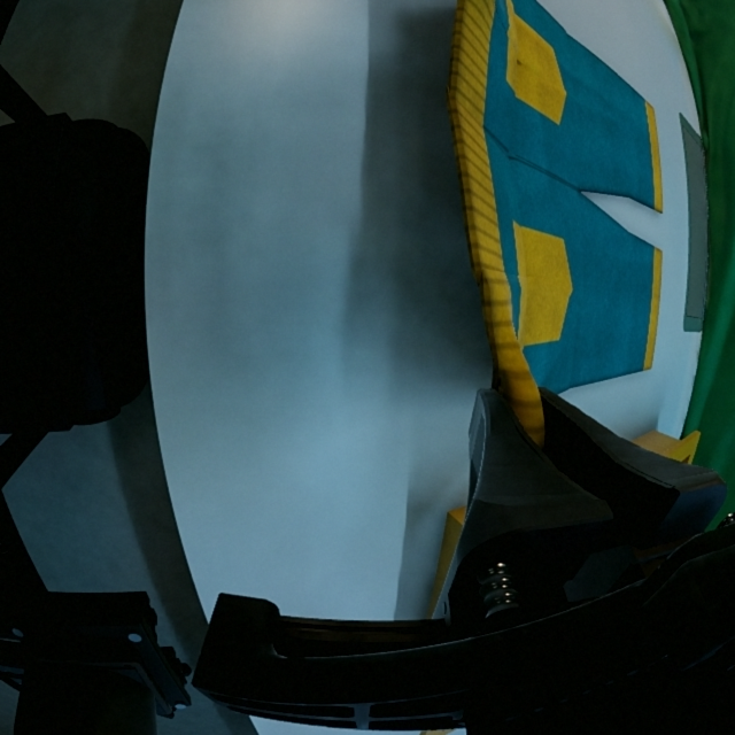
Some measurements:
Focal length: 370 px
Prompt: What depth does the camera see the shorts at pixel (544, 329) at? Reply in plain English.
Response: 0.207 m from the camera.

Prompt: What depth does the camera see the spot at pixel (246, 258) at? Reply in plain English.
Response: 0.150 m from the camera.

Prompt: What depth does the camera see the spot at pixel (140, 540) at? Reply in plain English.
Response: 0.857 m from the camera.

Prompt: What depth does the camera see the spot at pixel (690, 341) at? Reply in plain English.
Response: 0.372 m from the camera.

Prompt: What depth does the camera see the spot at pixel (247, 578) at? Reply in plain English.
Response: 0.185 m from the camera.

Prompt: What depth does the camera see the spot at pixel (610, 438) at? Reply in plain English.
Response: 0.081 m from the camera.

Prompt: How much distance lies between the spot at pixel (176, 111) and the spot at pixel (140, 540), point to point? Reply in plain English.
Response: It's about 1.111 m.

